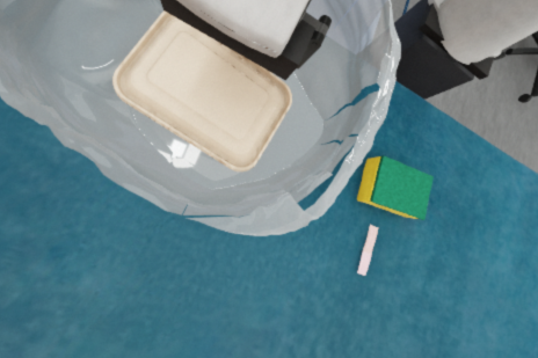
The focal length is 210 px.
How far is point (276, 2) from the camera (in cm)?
10.0
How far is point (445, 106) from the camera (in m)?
1.359
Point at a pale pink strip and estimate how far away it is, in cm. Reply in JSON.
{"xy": [370, 234], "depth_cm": 33.2}
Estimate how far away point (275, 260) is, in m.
0.294
